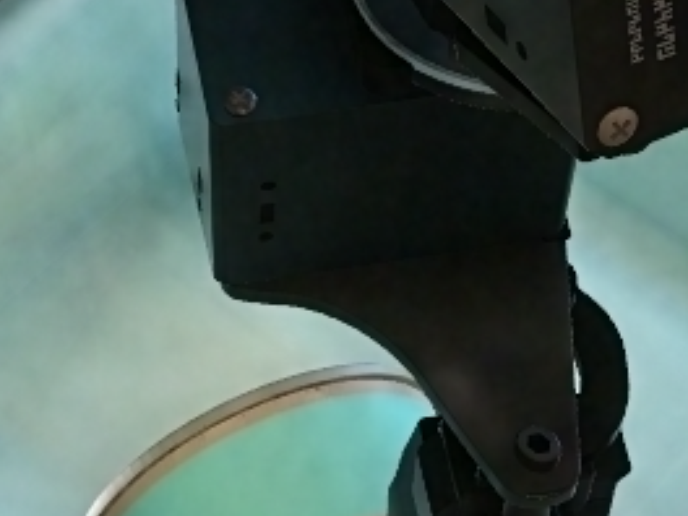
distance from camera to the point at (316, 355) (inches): 22.7
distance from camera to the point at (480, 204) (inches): 15.7
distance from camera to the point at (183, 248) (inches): 23.2
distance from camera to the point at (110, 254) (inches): 23.1
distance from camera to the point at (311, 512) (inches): 19.1
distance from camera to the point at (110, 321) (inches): 22.8
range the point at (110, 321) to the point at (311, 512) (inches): 4.1
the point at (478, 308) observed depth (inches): 15.9
